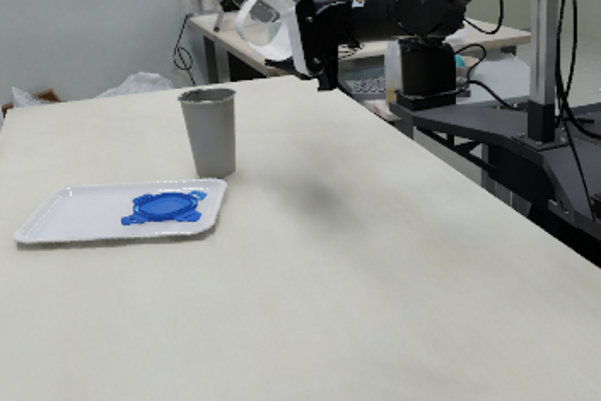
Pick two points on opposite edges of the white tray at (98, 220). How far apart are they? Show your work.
Actual span ≈ 25.8 cm
Edges: (30, 215), (219, 205)
Apparent span = √((219 - 30)² + (215 - 205)²) = 189 px
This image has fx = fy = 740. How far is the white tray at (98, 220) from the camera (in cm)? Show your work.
Depth = focal length · actual span / apparent span = 740 · 25.8 / 189 = 101.0 cm
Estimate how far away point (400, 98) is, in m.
1.36
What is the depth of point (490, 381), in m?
0.65
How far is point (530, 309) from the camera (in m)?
0.75
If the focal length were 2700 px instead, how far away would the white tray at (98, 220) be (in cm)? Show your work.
Depth = focal length · actual span / apparent span = 2700 · 25.8 / 189 = 368.6 cm
